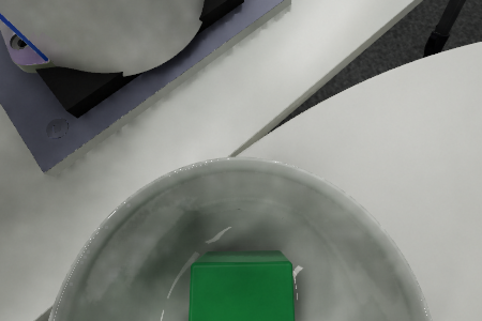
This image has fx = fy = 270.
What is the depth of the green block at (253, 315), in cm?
12.5
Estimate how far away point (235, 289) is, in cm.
13.0
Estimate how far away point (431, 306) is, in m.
0.182
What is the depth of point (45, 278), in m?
0.189
